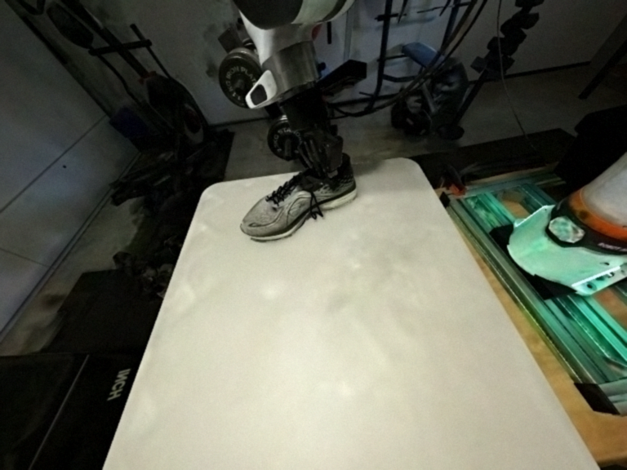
Query: What's the distance to the spot at (447, 321) from the camera position? Use a full sentence.
Result: The depth of the spot at (447, 321) is 32.4 centimetres.
Query: For my depth test, please say which of the spot at (150, 258) and the spot at (343, 186) is the farther object. Use a full sentence.
Result: Out of the spot at (150, 258) and the spot at (343, 186), the one further from the camera is the spot at (150, 258).
Query: Estimate the distance from the camera to the spot at (406, 412). Use a full sentence.
Result: The z-distance from the camera to the spot at (406, 412) is 26.9 centimetres.
Query: Let me know the depth of the spot at (164, 219). Use a full sentence.
Result: Looking through the camera, the spot at (164, 219) is about 178.7 centimetres away.
Query: Give me the direct distance from the spot at (181, 381) to the spot at (343, 186). Use a full sentence.
Result: The straight-line distance between the spot at (181, 381) and the spot at (343, 186) is 45.1 centimetres.
Query: please estimate depth for the spot at (181, 381)
Use a full sentence.
Result: Measured from the camera, the spot at (181, 381) is 31.9 centimetres away.
Query: Estimate how far from the lens the spot at (282, 423) is. Use a full sentence.
Result: The image puts the spot at (282, 423) at a depth of 27.7 centimetres.
